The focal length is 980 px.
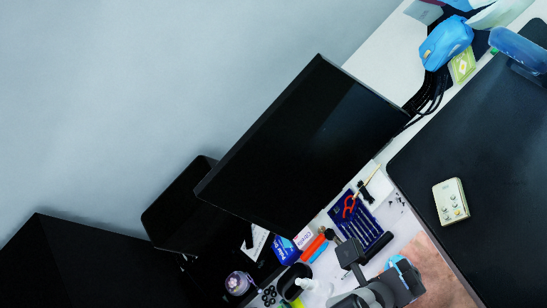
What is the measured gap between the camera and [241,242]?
6.566ft

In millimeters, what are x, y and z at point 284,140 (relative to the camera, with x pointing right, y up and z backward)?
(19, 23, -1699)

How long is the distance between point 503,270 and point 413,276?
0.515 ft

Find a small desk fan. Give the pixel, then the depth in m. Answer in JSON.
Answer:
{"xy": [534, 58], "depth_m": 1.608}

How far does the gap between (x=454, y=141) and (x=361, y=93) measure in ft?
0.70

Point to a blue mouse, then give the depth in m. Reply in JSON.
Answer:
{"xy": [454, 27], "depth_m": 1.784}

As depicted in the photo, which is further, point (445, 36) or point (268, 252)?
point (268, 252)

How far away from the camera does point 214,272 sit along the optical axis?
2.02 metres

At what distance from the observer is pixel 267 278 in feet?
6.37

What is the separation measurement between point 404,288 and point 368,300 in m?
0.08

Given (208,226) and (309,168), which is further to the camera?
(208,226)

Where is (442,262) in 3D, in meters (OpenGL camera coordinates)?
(0.298, -0.191, -1.728)

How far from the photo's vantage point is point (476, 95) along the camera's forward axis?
1773 millimetres

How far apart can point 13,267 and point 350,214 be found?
0.65m

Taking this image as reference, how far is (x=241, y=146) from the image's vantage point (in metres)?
1.68

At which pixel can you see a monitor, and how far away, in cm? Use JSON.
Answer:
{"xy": [315, 140], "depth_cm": 172.5}

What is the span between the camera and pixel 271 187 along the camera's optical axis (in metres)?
1.76

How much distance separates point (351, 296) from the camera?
1491 mm

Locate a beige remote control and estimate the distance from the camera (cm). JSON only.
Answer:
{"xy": [450, 199], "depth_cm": 173.7}

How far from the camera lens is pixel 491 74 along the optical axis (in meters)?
1.76

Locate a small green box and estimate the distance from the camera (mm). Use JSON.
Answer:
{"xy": [461, 63], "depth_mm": 1794}
